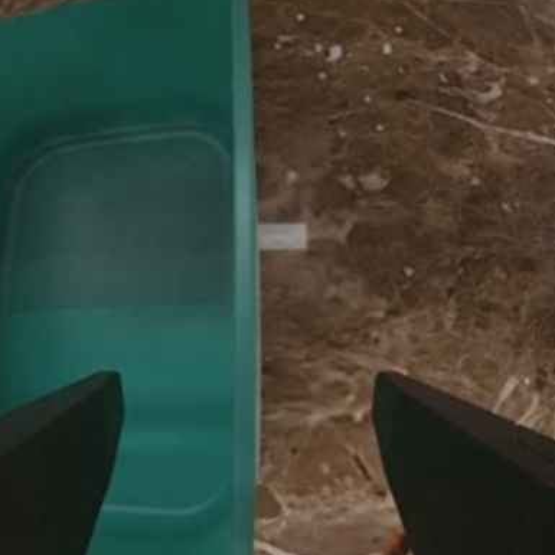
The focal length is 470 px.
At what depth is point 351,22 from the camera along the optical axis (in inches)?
11.05

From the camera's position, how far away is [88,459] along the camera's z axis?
6.8cm

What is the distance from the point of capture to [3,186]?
244 mm

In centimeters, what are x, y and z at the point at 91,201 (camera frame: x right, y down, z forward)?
(-10.1, -4.4, 24.5)

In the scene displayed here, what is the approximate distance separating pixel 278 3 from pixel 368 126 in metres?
0.114

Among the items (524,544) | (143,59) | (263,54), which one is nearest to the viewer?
(524,544)

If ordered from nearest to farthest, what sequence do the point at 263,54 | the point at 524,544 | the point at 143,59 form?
1. the point at 524,544
2. the point at 143,59
3. the point at 263,54

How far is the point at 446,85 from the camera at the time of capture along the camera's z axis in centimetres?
26.7

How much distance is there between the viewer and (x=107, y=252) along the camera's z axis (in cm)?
23.7

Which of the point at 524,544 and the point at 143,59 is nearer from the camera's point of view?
the point at 524,544

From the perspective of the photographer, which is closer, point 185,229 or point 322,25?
point 185,229

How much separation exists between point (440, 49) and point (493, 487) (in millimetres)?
297

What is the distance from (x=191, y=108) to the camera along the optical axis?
9.79 inches

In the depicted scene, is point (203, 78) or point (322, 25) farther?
point (322, 25)

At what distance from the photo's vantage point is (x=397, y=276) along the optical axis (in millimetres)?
235

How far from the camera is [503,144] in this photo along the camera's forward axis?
0.256 metres

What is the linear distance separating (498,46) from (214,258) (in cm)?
24.2

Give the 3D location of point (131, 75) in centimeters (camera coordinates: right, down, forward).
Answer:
(-7.2, -10.6, 22.1)

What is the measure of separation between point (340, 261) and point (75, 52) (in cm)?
16.9

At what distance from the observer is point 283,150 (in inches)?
10.02

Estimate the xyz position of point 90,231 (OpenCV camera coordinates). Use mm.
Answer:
(-100, -27, 240)

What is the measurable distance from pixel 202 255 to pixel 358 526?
0.508ft

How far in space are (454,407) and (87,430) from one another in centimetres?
5.9
